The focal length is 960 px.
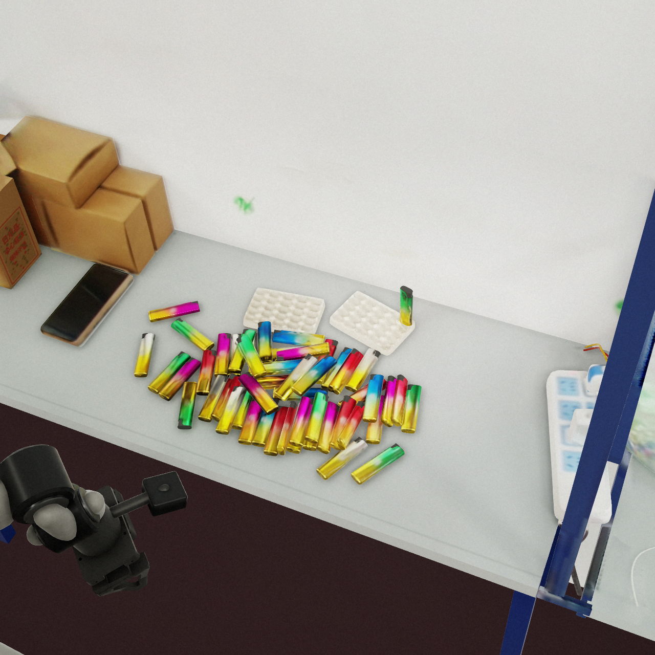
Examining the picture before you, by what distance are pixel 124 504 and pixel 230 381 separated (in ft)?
1.212

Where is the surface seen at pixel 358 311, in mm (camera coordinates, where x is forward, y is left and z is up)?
(1514, -50, 25)

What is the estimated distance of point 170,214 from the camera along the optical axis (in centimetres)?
163.6

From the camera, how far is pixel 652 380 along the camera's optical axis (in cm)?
127.4

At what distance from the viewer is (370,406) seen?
1.376 meters

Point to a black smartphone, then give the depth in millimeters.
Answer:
(85,318), 1526 millimeters

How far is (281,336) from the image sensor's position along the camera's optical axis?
1.481 m

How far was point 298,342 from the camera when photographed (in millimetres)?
1475

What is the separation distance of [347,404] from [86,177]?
55.8 centimetres

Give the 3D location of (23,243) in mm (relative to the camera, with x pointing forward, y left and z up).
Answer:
(1587, 503, 139)

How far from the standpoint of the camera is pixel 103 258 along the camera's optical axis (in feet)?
5.256

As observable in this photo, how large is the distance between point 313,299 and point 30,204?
495mm

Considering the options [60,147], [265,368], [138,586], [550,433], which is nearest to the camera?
[138,586]

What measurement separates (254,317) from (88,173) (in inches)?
13.73

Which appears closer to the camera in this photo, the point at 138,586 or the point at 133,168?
the point at 138,586

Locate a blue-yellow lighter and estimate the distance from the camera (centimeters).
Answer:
[263, 331], 147.8 centimeters

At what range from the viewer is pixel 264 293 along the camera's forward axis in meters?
1.552

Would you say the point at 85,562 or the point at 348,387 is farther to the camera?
the point at 348,387

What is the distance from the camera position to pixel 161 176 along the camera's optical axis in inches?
61.98
